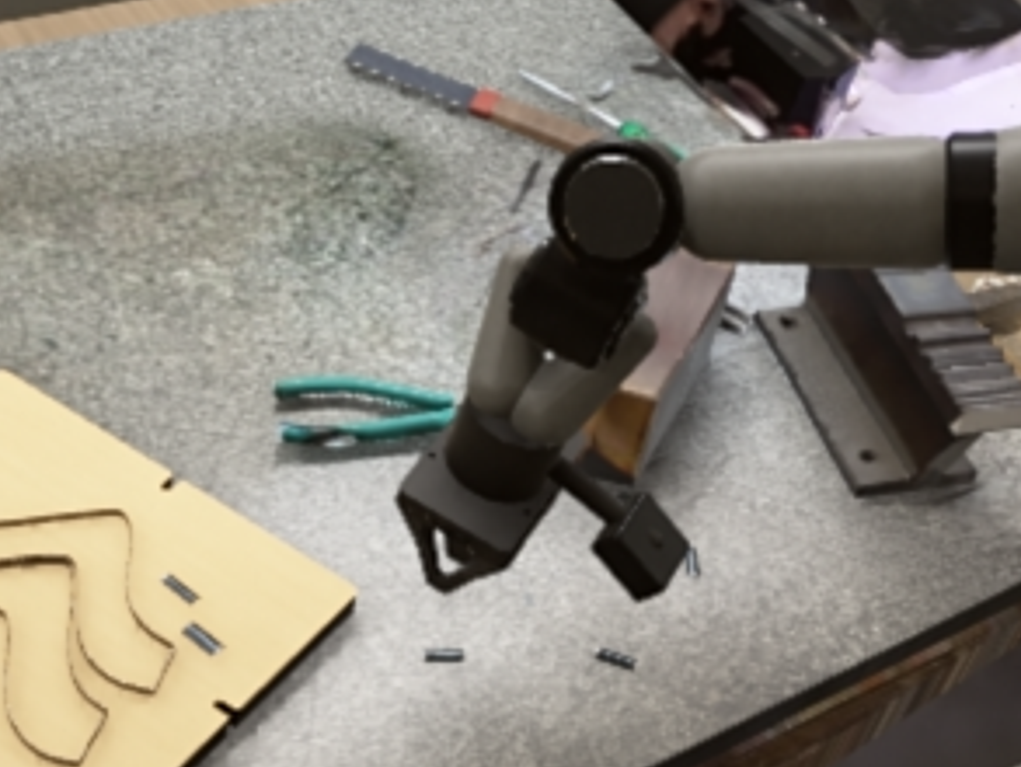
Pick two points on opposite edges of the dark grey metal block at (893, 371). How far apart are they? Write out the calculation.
Real size ≈ 13.1 cm
Edge pixels: (812, 421), (974, 323)
Size in the image = √((974 − 812)² + (421 − 323)²) = 189 px
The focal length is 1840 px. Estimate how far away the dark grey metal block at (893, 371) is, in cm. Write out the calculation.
Depth = focal length × real size ÷ size in the image = 1840 × 13.1 ÷ 189 = 127.5 cm
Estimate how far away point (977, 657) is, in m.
1.23
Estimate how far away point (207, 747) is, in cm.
97.2
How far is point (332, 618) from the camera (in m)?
1.04
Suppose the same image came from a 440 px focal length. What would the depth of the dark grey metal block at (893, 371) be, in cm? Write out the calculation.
Depth = focal length × real size ÷ size in the image = 440 × 13.1 ÷ 189 = 30.5 cm
